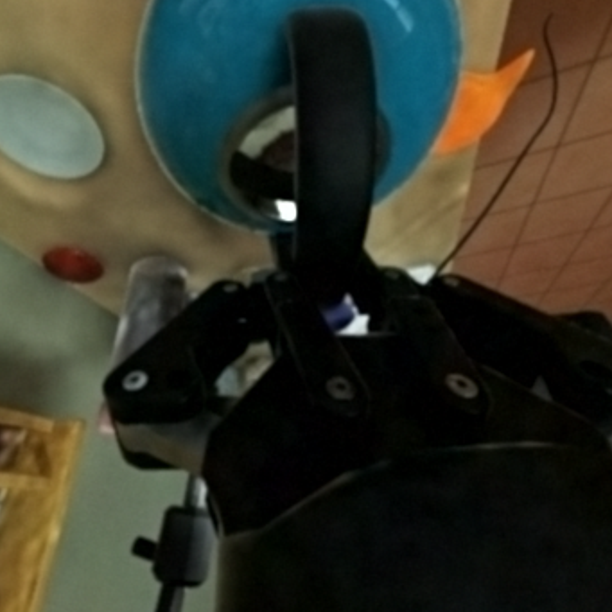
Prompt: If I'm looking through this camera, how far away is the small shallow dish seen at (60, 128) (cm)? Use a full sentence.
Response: The distance between the lens and the small shallow dish seen at (60, 128) is 23.9 centimetres.

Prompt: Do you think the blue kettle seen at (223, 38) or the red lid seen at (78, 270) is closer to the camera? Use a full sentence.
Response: Between the red lid seen at (78, 270) and the blue kettle seen at (223, 38), the nearer to the camera turns out to be the blue kettle.

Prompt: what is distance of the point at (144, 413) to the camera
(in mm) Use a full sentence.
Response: The depth of the point at (144, 413) is 74 millimetres.

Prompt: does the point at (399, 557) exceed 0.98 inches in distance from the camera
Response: Yes.

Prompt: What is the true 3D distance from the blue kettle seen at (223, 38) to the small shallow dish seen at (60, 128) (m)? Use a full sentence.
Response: The distance of the blue kettle seen at (223, 38) from the small shallow dish seen at (60, 128) is about 0.209 metres.

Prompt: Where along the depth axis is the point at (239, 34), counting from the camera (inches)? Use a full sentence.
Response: The depth of the point at (239, 34) is 5.1 inches.

